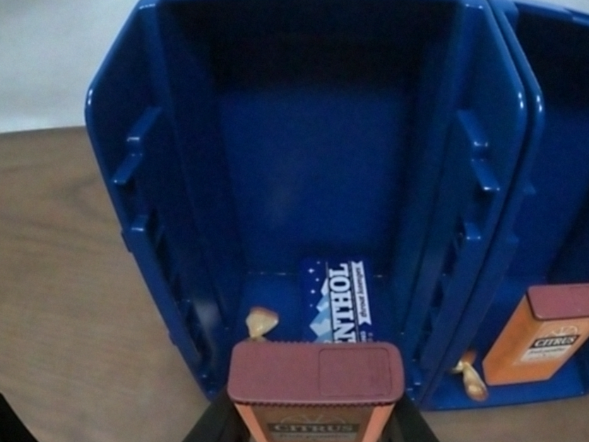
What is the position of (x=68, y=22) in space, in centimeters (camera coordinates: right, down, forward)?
(-20.4, -17.3, 29.6)

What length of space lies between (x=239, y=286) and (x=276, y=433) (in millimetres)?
121

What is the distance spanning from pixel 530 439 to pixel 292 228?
162 millimetres

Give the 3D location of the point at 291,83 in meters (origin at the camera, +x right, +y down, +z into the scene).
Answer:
(-0.002, -0.054, 0.155)

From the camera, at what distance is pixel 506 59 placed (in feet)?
0.257

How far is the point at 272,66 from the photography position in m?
0.151

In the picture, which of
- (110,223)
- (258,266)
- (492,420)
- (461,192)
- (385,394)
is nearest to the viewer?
(385,394)

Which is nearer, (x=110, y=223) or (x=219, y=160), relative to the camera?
(x=219, y=160)

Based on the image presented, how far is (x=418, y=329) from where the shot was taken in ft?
0.494

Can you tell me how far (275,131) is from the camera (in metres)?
0.171

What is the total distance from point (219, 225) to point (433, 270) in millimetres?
93

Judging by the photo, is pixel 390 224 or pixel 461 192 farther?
pixel 390 224

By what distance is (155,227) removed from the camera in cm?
11.9

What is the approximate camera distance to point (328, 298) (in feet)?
0.624

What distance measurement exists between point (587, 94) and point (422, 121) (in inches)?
3.16

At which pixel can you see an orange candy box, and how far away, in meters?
(299, 394), 0.083 meters

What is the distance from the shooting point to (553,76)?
13.6 cm

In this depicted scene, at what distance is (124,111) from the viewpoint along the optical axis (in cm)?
9.8
